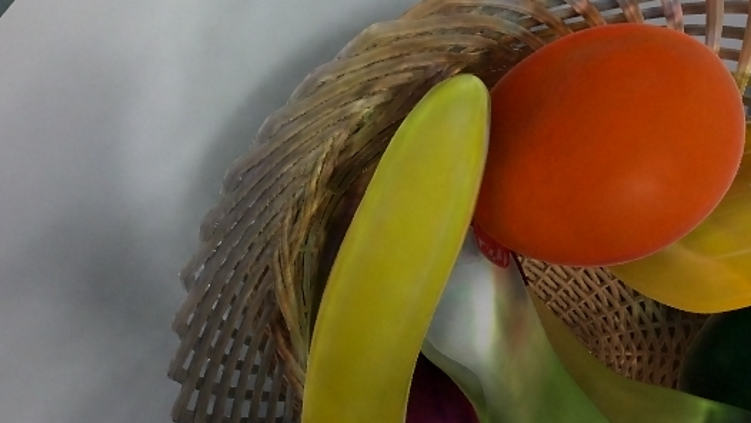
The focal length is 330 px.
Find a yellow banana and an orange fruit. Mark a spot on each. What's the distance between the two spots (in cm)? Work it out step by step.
Yellow banana: pixel (374, 357), depth: about 9.1 cm
Orange fruit: pixel (641, 146), depth: about 7.2 cm
Gap in the image plane: about 7.9 cm
Depth gap = 9.1 - 7.2 = 1.9 cm
Distance = sqrt(gap in the image plane^2 + depth gap^2) = sqrt(7.9^2 + 1.9^2) = 8.1 cm
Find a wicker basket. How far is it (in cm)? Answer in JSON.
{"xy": [351, 90], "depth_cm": 10.0}
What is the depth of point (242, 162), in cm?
8.0
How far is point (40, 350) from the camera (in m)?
0.148
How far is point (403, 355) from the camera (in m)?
0.091
